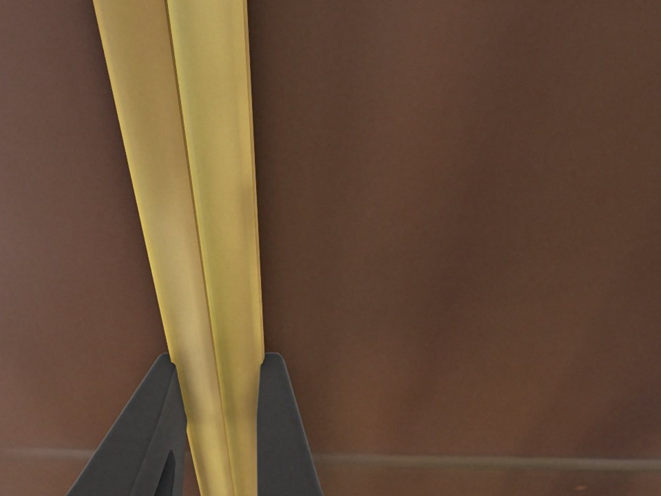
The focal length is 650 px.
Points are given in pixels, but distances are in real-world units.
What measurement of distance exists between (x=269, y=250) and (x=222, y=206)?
1.03 inches

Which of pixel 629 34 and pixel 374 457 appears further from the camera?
pixel 374 457

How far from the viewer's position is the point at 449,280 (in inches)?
4.33

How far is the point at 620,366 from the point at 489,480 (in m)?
0.05

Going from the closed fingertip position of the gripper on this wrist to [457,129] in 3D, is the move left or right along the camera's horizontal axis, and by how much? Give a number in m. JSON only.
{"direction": "right", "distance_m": 0.036}

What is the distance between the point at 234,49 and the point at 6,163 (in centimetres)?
4.6

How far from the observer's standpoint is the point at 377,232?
4.02 inches

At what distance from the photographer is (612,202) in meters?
0.10

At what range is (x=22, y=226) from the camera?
99 mm

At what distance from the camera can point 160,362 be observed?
10.2 cm

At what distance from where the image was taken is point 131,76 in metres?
0.07

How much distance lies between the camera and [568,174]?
0.10 meters

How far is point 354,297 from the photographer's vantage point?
11.2 centimetres

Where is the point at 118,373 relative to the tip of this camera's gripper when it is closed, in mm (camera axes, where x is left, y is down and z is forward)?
(23, 3, 14)

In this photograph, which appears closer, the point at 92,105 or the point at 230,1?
the point at 230,1

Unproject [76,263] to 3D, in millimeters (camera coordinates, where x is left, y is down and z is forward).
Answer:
(42, 3, 104)

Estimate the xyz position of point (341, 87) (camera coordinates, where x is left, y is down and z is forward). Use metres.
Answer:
(-0.001, -0.021, 0.084)

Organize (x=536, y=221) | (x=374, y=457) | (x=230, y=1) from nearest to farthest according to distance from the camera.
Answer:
(x=230, y=1) → (x=536, y=221) → (x=374, y=457)

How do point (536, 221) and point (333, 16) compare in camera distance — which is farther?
point (536, 221)

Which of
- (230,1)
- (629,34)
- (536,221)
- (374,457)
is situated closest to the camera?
(230,1)

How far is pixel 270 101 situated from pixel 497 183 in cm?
3.6

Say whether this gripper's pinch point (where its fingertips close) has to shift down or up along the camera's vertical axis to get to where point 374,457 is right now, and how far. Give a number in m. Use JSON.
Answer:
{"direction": "down", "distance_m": 0.027}

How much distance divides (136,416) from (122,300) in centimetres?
2.8

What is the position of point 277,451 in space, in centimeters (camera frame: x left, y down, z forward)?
(0.7, 2.6, 8.3)

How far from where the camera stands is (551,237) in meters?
0.10

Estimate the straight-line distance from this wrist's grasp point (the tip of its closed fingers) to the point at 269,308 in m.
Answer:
0.01

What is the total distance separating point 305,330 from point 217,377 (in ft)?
0.07
